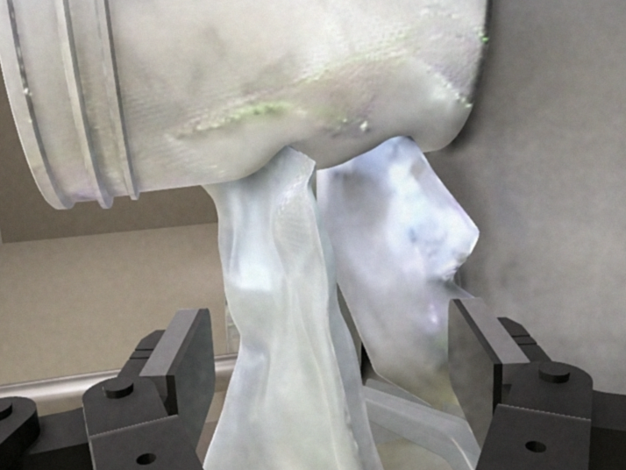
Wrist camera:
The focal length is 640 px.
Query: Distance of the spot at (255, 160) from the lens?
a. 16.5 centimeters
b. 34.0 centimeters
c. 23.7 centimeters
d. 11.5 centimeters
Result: c. 23.7 centimeters
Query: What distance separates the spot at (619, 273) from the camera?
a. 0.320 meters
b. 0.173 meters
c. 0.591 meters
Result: b. 0.173 meters
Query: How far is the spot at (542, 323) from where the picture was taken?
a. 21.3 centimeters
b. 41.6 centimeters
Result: a. 21.3 centimeters
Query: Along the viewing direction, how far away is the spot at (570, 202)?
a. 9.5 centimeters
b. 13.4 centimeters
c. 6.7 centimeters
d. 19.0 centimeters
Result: d. 19.0 centimeters
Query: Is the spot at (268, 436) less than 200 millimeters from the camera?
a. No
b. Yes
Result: a. No
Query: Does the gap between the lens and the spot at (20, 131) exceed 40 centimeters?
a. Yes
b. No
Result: b. No
